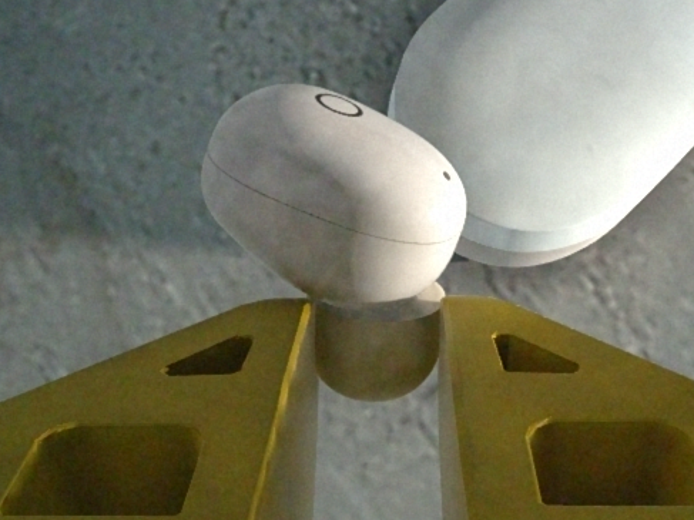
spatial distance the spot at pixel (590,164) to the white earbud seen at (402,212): 8.2 cm
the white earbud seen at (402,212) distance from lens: 8.9 cm
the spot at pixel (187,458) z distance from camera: 8.0 cm
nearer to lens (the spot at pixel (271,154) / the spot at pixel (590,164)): the spot at pixel (271,154)
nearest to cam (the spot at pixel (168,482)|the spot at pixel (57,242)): the spot at pixel (168,482)
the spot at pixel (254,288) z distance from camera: 18.6 cm
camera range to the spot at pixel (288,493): 8.3 cm
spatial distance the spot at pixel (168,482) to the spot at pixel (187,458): 0.3 cm
